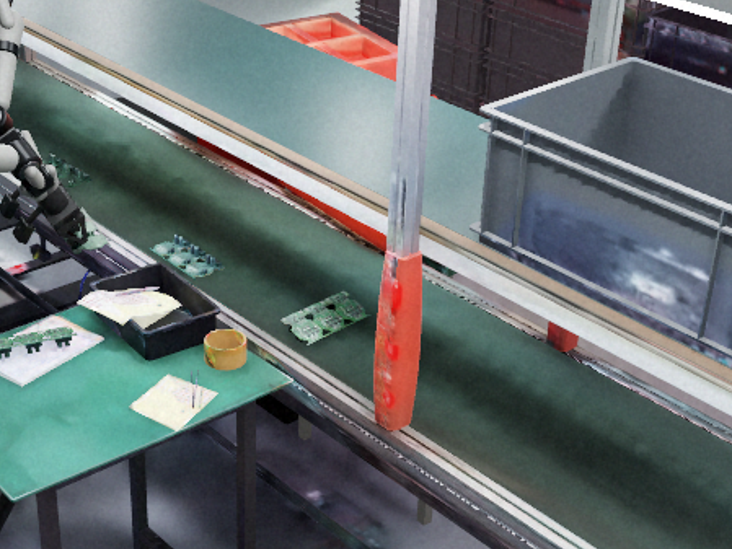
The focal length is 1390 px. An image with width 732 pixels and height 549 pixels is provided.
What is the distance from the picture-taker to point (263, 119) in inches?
106.95

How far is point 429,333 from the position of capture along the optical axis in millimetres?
2826

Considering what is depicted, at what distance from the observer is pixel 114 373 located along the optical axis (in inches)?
104.91

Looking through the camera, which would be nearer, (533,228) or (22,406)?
(533,228)

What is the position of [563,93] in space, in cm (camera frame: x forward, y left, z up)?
(229.7, -31.2, 28.8)

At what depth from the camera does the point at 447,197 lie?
7.993 feet

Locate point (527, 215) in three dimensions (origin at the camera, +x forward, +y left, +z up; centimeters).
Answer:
(219.6, -24.5, 8.9)

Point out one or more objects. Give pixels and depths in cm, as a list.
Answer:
- grey crate (659, 189): 199.2 cm
- green conveyor belt (628, 483): 242.0 cm
- circuit board (320, 310): 283.6 cm
- cream paper sheet (136, 303): 281.0 cm
- red wrapped post (393, 349): 241.2 cm

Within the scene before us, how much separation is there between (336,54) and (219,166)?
440 millimetres

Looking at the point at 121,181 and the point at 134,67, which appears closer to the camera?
the point at 134,67

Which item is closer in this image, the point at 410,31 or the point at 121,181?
the point at 410,31

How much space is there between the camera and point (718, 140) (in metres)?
2.315

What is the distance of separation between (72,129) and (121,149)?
0.192 metres

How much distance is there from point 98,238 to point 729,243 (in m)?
1.464

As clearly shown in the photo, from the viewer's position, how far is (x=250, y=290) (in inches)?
116.03

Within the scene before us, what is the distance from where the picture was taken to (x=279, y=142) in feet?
8.603

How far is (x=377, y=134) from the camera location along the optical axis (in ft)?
8.760

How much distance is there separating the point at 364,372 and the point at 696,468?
2.060ft
